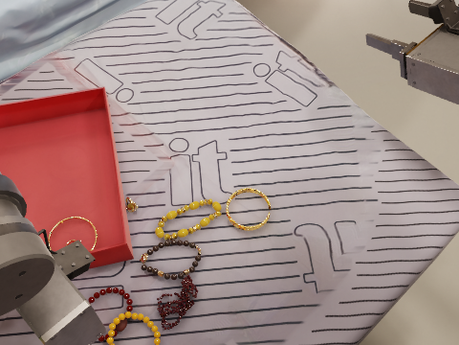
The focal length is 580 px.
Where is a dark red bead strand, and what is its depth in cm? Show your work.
Position in the image: (186, 280)
Endpoints: (161, 321), (195, 285)
Span in pixels = √((195 − 161)² + (321 − 285)²) = 50 px
Actual span ≈ 5.7 cm
Depth = focal length × actual span ÷ span in pixels = 580 × 5.7 ÷ 50 = 66.1 cm
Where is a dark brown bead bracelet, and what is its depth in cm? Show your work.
Position in the image: (168, 276)
Endpoints: (140, 259), (200, 259)
Span in pixels = 200 − 140 = 60 px
Actual span ≈ 7.5 cm
Depth = focal length × actual span ÷ span in pixels = 580 × 7.5 ÷ 60 = 72.5 cm
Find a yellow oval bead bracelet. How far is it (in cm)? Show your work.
Position in the image: (195, 205)
Endpoints: (155, 233), (220, 205)
Span in pixels = √((220 − 155)² + (233 − 205)²) = 71 px
Actual span ≈ 9.1 cm
Depth = focal length × actual span ÷ span in pixels = 580 × 9.1 ÷ 71 = 74.3 cm
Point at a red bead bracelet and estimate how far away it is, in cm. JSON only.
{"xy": [115, 291], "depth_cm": 69.9}
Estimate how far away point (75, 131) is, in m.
0.816
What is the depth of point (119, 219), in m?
0.749
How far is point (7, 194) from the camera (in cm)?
31.7
